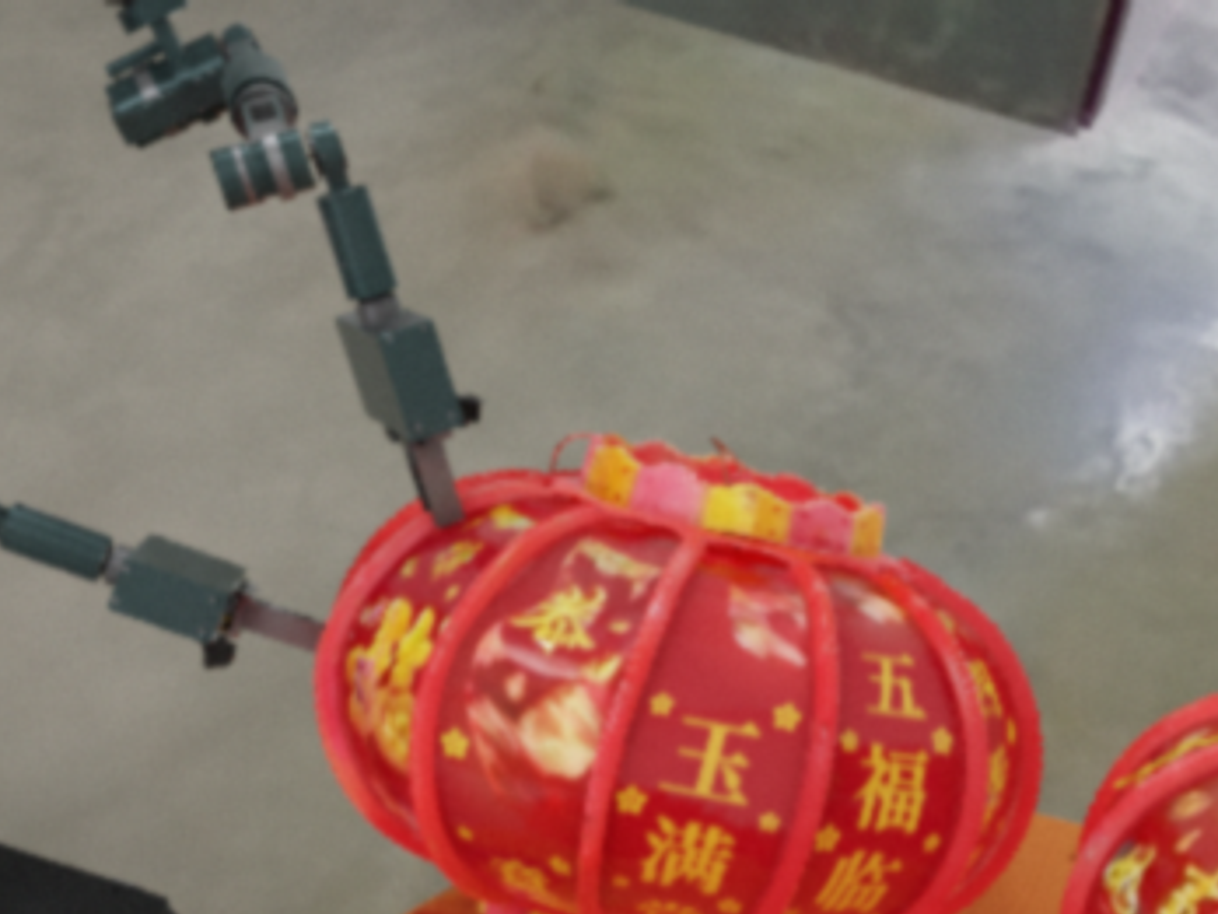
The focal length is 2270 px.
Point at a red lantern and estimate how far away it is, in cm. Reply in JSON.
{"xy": [701, 824], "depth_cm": 167.9}
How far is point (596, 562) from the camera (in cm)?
173.3
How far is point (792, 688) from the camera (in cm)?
168.6
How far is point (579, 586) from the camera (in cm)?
172.0
